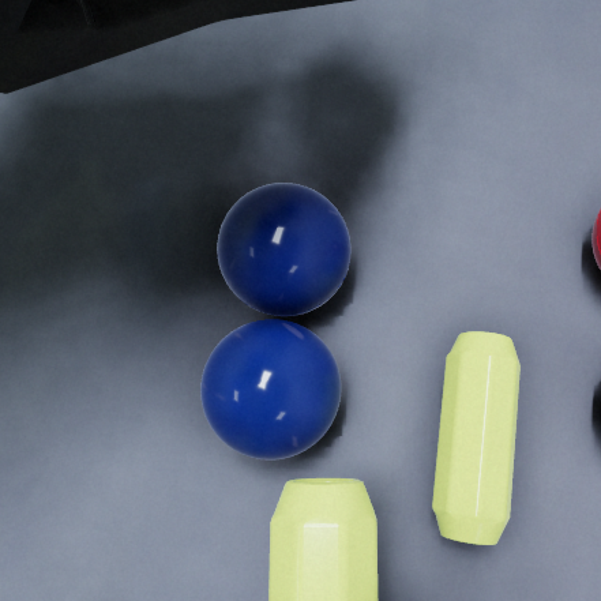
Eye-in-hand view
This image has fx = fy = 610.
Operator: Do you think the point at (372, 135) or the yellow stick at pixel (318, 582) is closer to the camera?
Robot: The yellow stick at pixel (318, 582) is in front.
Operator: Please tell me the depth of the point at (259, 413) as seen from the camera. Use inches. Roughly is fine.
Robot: Looks like 5 in.
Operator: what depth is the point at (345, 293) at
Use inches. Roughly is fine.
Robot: Roughly 7 in from the viewpoint.
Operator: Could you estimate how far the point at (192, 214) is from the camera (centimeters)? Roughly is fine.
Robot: Around 18 cm.
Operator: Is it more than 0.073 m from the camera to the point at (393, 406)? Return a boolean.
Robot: True
